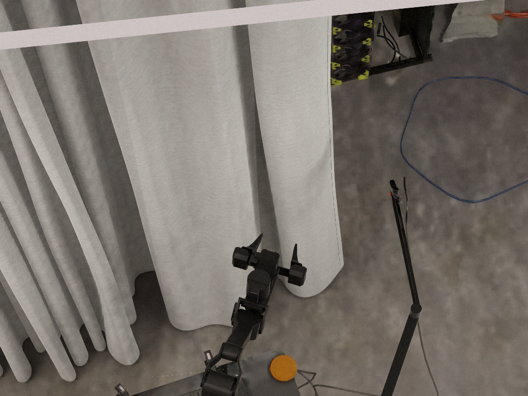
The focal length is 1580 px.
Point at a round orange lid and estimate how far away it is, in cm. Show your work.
Pixel: (283, 367)
Edge pixels: (283, 354), (283, 381)
Apparent size = 381 - 354 = 27 px
Actual size ≈ 6.9 cm
Depth = focal length × actual size / apparent size = 1580 × 6.9 / 27 = 403.8 cm
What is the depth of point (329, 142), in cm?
397.6
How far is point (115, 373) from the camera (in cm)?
490.6
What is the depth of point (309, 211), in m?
4.234
